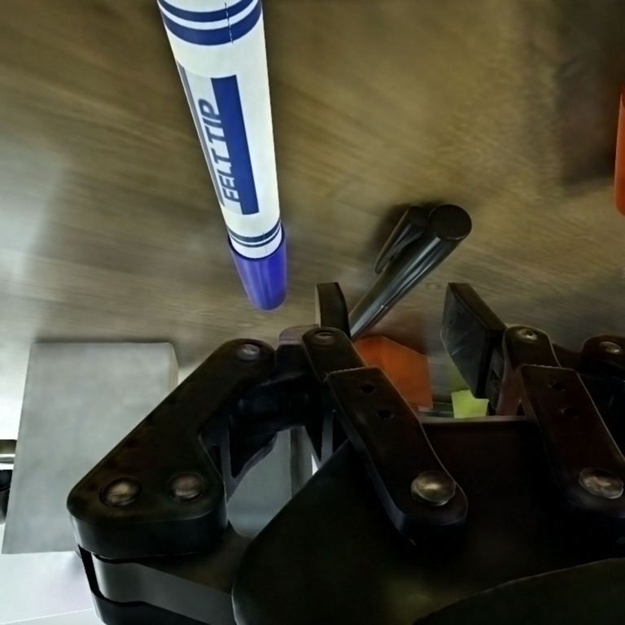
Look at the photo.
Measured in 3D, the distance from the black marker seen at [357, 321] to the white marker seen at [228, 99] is 142 millimeters.
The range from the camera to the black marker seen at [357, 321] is 215 millimeters.
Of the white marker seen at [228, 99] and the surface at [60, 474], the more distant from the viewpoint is the surface at [60, 474].
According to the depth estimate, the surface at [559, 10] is 87 millimeters from the camera.
